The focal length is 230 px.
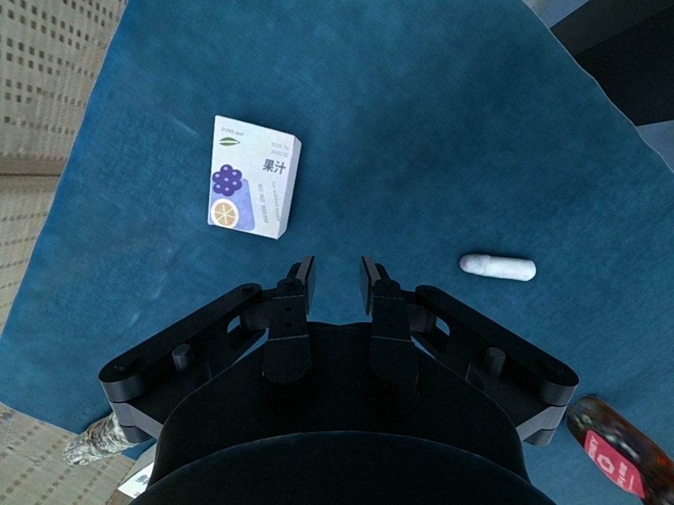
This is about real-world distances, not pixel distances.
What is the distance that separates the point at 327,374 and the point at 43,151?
782 millimetres

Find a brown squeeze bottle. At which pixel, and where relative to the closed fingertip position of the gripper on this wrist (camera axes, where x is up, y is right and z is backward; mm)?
(617,434), offset (-200, 328, -120)

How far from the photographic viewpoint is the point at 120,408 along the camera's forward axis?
0.06 meters

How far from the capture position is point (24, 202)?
1.655 feet

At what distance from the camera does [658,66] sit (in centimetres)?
26.1

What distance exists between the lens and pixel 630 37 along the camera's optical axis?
0.839ft

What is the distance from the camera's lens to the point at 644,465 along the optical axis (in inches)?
9.79

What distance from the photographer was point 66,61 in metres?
0.46

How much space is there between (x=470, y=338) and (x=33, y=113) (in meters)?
0.79

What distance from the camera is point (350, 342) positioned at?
0.08 m

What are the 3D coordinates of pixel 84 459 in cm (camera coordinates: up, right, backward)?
(-26.8, -32.7, -30.3)

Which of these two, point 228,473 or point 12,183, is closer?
point 228,473

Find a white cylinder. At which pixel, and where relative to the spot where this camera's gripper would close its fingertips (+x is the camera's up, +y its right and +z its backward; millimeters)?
(525, 267), offset (-3, 195, -89)

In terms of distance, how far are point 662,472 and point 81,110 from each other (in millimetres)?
1092

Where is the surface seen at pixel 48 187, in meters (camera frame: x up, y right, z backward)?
(0.146, -0.649, -0.526)

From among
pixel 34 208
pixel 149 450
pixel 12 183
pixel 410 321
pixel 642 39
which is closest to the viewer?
pixel 410 321

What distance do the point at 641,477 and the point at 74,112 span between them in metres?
1.08

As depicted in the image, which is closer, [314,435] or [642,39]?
[314,435]

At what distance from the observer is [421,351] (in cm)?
7.4
